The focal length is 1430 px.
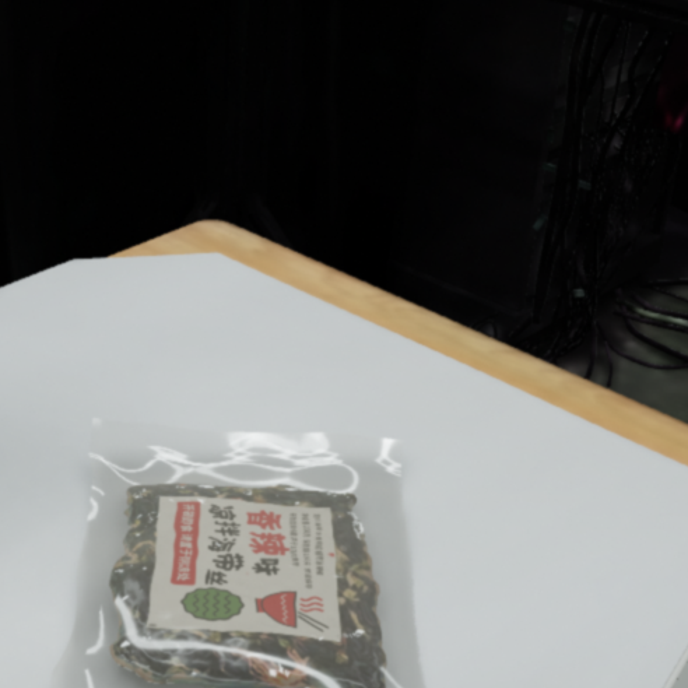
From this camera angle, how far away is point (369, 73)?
2.296m

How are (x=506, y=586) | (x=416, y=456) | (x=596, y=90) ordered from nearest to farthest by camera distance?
(x=506, y=586)
(x=416, y=456)
(x=596, y=90)

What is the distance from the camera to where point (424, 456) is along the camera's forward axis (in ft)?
3.021

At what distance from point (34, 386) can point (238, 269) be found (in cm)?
23.7

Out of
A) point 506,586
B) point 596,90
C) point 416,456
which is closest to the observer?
point 506,586

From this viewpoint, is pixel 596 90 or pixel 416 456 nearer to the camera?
pixel 416 456

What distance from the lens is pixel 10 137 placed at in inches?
86.84

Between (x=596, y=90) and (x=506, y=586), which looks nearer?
(x=506, y=586)

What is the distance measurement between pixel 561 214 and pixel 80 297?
3.898 ft

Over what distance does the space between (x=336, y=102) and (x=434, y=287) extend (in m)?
0.345

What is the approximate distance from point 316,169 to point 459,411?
1.464 meters

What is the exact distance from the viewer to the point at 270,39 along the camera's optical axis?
208.5cm

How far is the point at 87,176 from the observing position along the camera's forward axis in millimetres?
2390

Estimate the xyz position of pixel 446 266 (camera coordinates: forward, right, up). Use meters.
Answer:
(2.363, 0.167, 0.127)

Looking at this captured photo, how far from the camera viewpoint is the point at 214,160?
214.3 centimetres

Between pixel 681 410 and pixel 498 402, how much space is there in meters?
1.357

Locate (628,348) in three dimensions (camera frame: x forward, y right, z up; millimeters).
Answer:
(2441, 472, -8)

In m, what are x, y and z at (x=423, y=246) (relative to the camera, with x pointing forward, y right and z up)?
(2.382, 0.129, 0.161)

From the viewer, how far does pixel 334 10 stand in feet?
7.404

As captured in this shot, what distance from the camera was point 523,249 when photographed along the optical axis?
2.250 m

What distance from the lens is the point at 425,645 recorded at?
2.500 feet

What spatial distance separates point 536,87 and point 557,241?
0.748 ft
